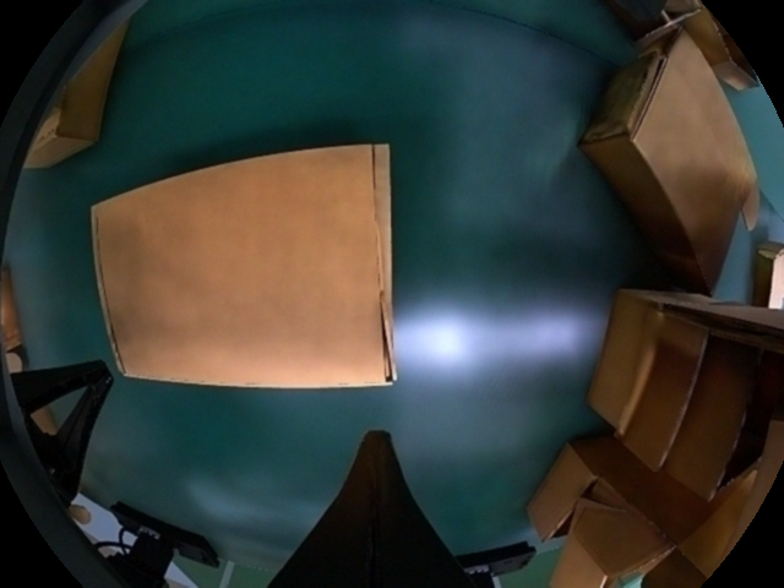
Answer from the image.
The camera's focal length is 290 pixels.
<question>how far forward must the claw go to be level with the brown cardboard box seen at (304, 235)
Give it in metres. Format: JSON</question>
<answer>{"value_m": 0.061}</answer>
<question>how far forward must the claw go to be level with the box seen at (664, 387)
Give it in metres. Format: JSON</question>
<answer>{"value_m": 0.027}</answer>
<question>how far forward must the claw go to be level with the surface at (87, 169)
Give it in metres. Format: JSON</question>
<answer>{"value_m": 0.124}</answer>
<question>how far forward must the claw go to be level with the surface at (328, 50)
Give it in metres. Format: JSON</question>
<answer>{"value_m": 0.144}</answer>
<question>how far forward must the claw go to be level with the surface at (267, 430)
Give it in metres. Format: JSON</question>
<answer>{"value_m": 0.084}</answer>
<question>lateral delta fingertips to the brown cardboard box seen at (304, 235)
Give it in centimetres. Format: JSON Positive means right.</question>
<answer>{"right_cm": -3.2}</answer>
